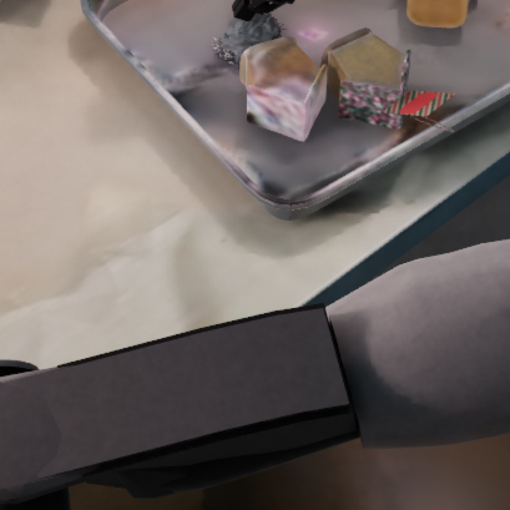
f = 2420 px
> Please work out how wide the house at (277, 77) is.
Roughly 0.08 m.
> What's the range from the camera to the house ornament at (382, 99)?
1.99 m, roughly.
